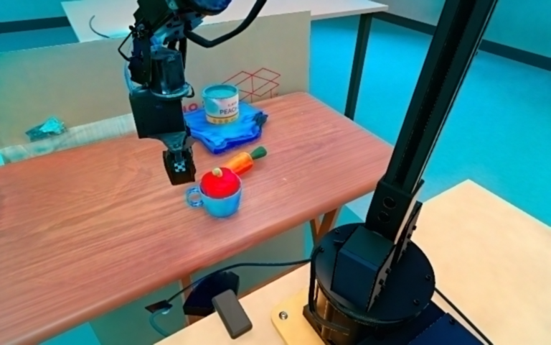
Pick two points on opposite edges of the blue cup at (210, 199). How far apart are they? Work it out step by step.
Actual span ≈ 6.9 cm
Edge pixels: (185, 201), (240, 197)
Span in the image = √((240 − 185)² + (201 − 197)²) = 55 px
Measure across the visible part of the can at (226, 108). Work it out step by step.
Actual span ≈ 6.1 cm
Edge pixels: (205, 111), (238, 107)
Span in the image = √((238 − 205)² + (111 − 107)²) = 33 px
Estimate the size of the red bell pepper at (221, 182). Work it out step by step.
Actual span ≈ 4.9 cm
Edge pixels: (200, 182), (240, 182)
Span in the image = 240 − 200 = 40 px
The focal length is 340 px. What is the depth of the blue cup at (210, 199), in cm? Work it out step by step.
Depth = focal length × actual span / span in the image = 340 × 6.9 / 55 = 42.7 cm
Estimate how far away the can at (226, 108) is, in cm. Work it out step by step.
Depth = focal length × actual span / span in the image = 340 × 6.1 / 33 = 62.8 cm
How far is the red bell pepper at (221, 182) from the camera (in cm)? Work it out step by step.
Depth = focal length × actual span / span in the image = 340 × 4.9 / 40 = 41.7 cm
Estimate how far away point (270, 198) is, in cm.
48.1
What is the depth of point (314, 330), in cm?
32.8
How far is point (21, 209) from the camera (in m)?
0.451
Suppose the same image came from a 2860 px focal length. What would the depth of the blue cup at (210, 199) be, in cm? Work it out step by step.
Depth = focal length × actual span / span in the image = 2860 × 6.9 / 55 = 358.8 cm
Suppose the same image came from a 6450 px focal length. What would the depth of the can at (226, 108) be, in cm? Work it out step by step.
Depth = focal length × actual span / span in the image = 6450 × 6.1 / 33 = 1192.3 cm
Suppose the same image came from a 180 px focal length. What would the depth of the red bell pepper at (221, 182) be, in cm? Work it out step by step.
Depth = focal length × actual span / span in the image = 180 × 4.9 / 40 = 22.1 cm
